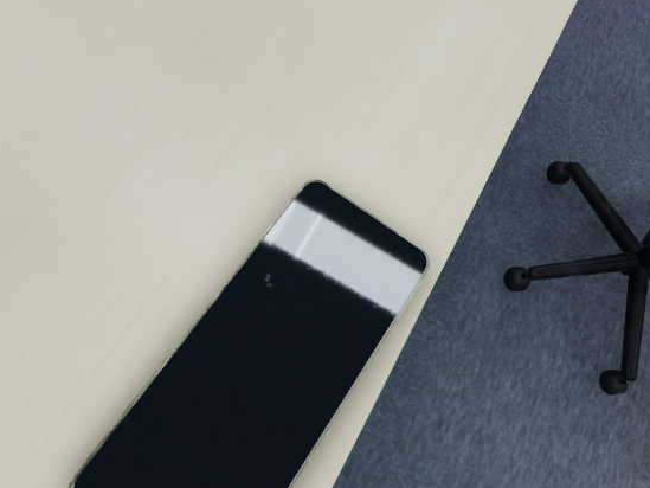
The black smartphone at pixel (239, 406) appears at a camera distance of 0.199 metres.
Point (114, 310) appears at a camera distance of 0.211 metres.
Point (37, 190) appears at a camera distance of 0.220 metres.
